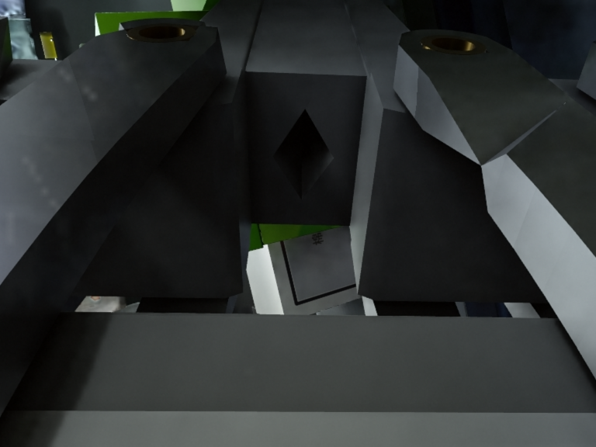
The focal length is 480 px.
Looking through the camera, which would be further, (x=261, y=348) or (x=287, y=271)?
(x=287, y=271)

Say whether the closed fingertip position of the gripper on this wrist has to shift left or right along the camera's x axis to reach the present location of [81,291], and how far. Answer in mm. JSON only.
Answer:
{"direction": "left", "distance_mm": 26}

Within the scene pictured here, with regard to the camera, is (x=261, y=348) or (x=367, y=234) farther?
(x=367, y=234)

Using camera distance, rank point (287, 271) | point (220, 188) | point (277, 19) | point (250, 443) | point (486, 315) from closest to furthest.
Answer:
point (250, 443) → point (220, 188) → point (277, 19) → point (486, 315) → point (287, 271)

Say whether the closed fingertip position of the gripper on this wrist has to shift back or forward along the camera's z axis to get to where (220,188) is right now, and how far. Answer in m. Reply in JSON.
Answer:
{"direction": "back", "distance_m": 0.055}

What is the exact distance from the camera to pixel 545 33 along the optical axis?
1.074ft

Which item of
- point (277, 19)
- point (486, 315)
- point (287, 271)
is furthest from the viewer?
point (287, 271)

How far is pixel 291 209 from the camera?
0.210 feet

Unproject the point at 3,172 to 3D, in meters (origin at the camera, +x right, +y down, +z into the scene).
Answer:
(-0.014, -0.002, 0.023)

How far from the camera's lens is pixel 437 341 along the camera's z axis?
0.071 feet

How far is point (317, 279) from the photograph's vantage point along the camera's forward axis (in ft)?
1.756

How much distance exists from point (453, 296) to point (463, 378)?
0.037m

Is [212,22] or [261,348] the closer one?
[261,348]

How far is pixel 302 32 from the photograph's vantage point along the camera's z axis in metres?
0.066

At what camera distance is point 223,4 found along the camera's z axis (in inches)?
2.91

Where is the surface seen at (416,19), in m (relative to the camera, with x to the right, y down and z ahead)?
(0.099, -0.169, 0.393)

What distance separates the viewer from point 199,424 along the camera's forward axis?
18mm

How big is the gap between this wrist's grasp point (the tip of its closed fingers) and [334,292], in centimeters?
45.8

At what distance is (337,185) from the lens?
0.062 meters

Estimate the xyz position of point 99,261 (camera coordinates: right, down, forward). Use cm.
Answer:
(-2.1, 0.4, 5.3)

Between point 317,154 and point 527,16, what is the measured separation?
0.345 m

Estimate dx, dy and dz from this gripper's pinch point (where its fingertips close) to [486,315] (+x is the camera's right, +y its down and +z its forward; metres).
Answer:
(0.156, 0.116, 0.288)

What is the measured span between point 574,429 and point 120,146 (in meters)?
0.025

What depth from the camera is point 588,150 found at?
2.7cm

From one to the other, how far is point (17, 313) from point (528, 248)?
0.078 ft
